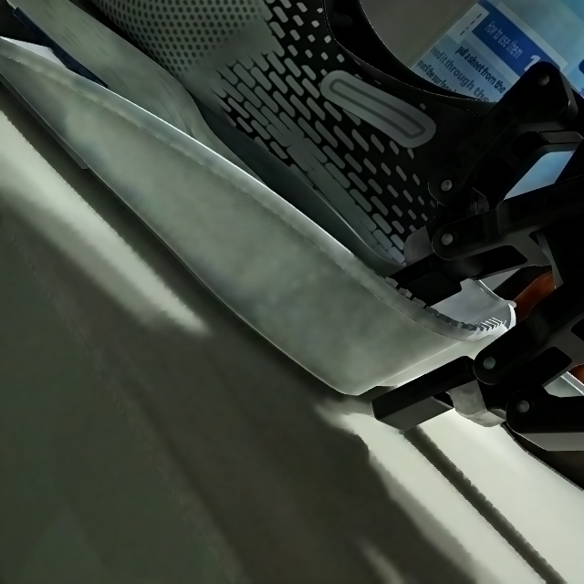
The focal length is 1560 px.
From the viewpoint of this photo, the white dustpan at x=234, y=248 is 19.8 in away.
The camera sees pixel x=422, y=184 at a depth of 22.7 in.
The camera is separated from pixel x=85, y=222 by 18.6 in.
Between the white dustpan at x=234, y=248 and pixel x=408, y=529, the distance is 4.1 in.
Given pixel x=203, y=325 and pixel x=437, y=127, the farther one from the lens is pixel x=437, y=127.
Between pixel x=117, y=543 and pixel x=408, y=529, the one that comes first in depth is pixel x=117, y=543.
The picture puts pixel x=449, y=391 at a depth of 19.9 in.
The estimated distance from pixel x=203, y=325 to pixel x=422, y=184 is 5.0 in.
